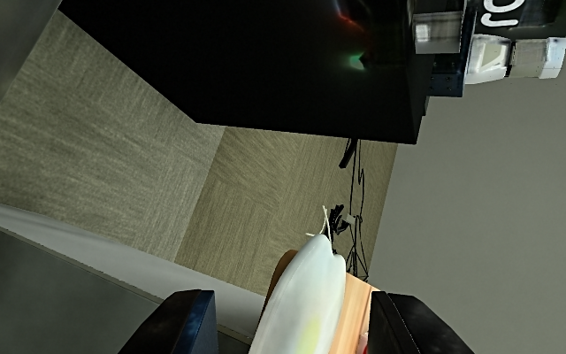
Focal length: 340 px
What's the forward offset of pixel (236, 303) from the fingertips along the tool axis?
A) 12.7 cm
B) 23.6 cm
C) 43.9 cm
D) 6.8 cm
A

What's the forward offset of the white fried egg from the fingertips along the tool axis (cm)?
1.3 cm

What's the forward offset of pixel (347, 337) from the fingertips along the tool axis?
A) 4.3 cm
B) 1.2 cm
C) 2.3 cm
D) 8.0 cm
D

